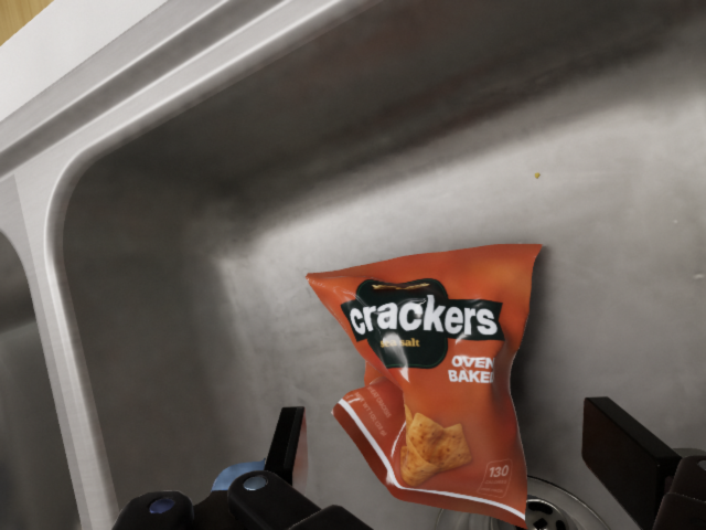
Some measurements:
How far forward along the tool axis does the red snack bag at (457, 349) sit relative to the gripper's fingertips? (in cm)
Still 8.6 cm.
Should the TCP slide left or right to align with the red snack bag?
Right, judging by the image.
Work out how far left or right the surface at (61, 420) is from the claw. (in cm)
Maybe 19.2 cm left.
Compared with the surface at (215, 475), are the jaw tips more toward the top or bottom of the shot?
The jaw tips are nearer the top of the shot than the surface at (215, 475).
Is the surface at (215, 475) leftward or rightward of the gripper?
Left, judging by the image.
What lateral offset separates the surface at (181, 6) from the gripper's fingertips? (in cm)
Maybe 9.9 cm left.
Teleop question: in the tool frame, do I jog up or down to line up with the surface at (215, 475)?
Move the gripper down.
